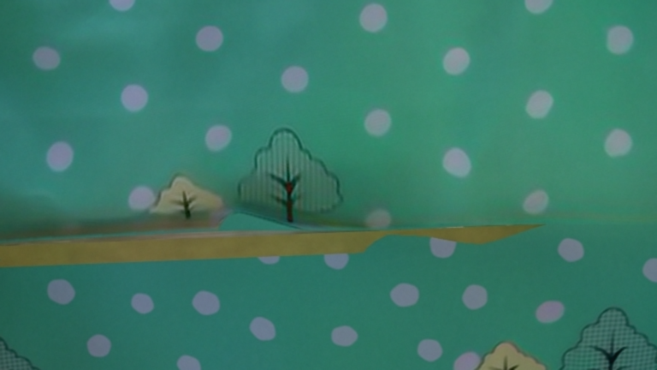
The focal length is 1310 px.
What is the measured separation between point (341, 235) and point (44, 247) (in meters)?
0.30

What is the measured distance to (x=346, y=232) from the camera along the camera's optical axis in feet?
4.26

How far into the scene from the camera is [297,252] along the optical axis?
4.301ft

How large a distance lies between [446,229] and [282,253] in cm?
16.5

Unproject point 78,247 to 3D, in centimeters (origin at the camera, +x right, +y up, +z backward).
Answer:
(-25.1, -6.2, -131.1)

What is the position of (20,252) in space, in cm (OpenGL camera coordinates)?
(-31.0, -6.8, -131.5)

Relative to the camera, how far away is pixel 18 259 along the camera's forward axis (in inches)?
51.94

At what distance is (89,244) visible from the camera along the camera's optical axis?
130.9cm

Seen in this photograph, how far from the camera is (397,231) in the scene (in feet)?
4.26

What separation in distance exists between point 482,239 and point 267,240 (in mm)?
215

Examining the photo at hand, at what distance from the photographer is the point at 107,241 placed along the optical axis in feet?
4.29

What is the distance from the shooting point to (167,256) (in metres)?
1.31

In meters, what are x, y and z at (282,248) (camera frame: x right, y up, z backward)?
(-0.046, -0.064, -1.309)

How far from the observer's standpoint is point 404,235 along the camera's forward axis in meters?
1.30

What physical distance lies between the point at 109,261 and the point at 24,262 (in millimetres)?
86

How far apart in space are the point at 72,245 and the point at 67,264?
0.077ft

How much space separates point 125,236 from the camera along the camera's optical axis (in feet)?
4.31

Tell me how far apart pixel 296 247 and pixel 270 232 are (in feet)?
0.10
